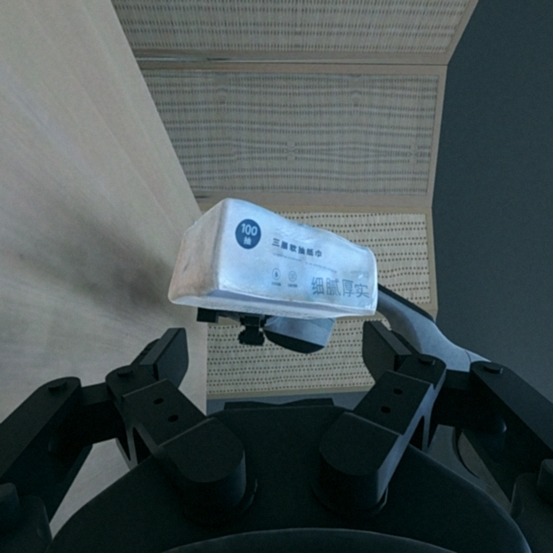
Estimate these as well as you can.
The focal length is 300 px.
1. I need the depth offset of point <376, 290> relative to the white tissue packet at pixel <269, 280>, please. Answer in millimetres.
~53 millimeters
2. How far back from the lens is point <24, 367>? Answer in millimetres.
~236 millimeters
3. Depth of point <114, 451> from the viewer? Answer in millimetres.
~365 millimeters
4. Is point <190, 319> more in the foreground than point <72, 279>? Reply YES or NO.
NO
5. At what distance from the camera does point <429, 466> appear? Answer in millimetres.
~63 millimeters
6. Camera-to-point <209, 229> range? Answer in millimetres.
~207 millimeters
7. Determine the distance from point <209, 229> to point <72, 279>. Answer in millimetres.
~183 millimeters
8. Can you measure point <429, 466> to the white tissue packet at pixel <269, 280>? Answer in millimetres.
~147 millimeters
